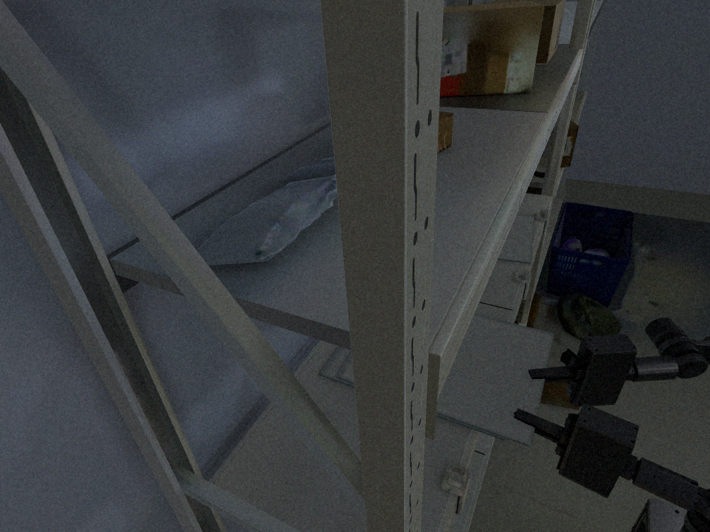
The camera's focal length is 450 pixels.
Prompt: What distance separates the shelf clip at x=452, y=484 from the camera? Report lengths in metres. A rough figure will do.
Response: 0.76 metres

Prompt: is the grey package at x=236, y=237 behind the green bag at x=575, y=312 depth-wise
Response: Nope

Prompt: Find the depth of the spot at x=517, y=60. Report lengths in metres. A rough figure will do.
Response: 0.94 metres

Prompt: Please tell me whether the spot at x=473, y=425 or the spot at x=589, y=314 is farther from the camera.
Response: The spot at x=589, y=314

